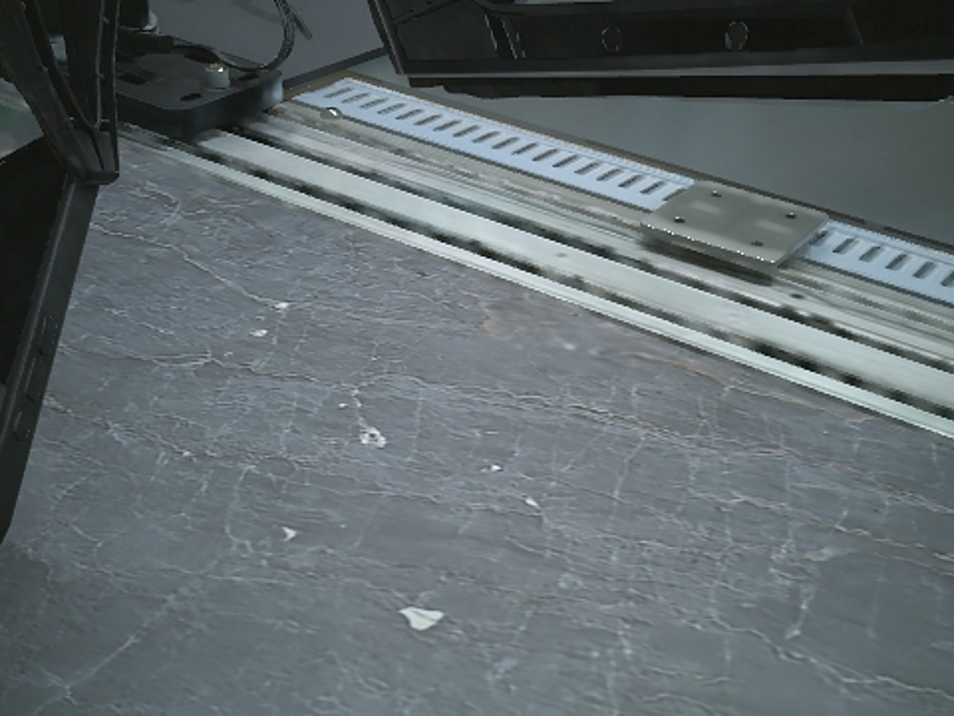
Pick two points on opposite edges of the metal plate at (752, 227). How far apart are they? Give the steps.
Real span ≈ 5.9 cm
Edges: (663, 203), (803, 242)
Apparent span = √((803 - 663)² + (242 - 203)²) = 145 px
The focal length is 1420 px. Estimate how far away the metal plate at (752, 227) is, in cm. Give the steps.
Depth = focal length · real span / apparent span = 1420 · 5.9 / 145 = 57.8 cm
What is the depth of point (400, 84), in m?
0.69
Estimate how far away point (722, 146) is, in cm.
64.1
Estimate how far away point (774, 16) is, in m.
0.18
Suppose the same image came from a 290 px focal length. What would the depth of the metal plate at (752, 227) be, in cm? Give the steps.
Depth = focal length · real span / apparent span = 290 · 5.9 / 145 = 11.8 cm
